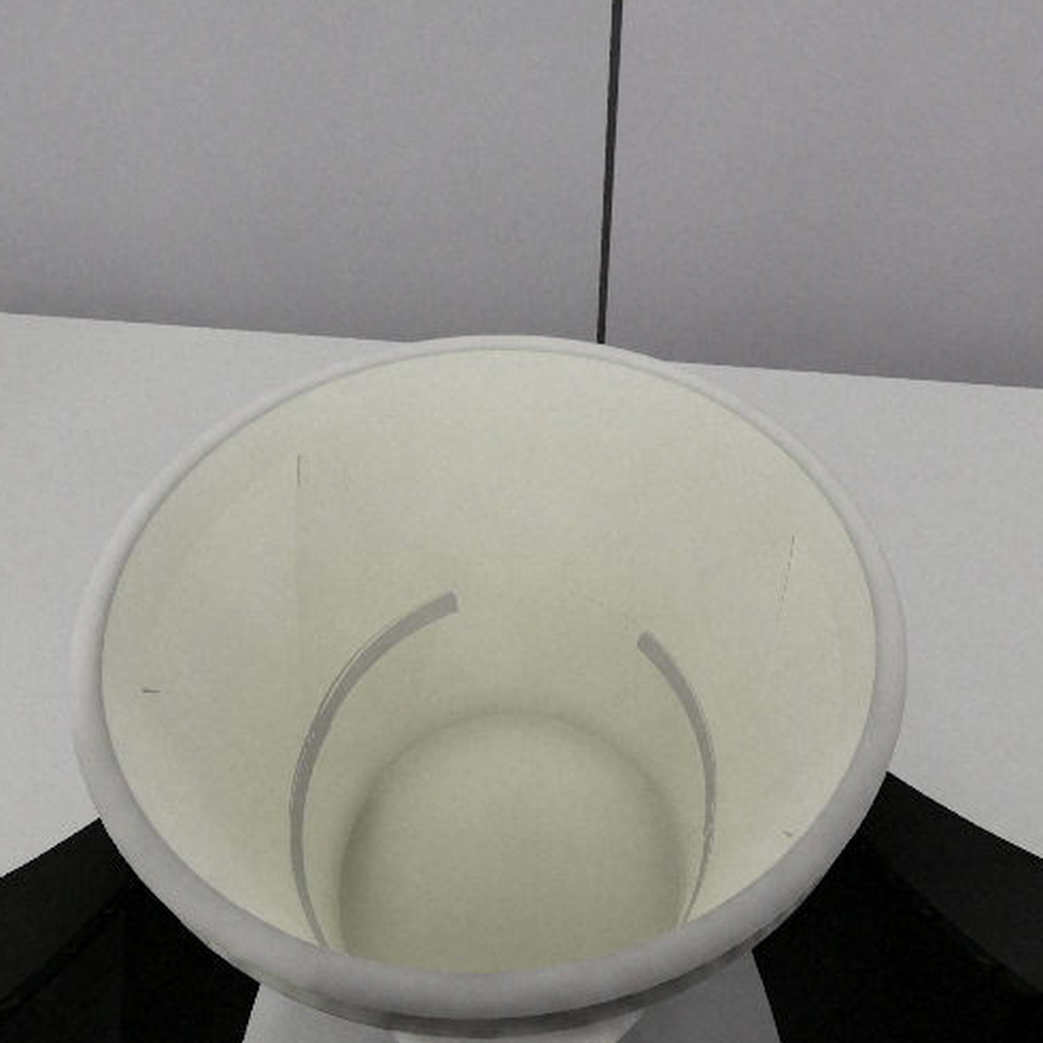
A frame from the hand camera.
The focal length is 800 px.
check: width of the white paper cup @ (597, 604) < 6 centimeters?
No
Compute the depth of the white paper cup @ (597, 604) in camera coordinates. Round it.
I'd estimate 12 centimeters.
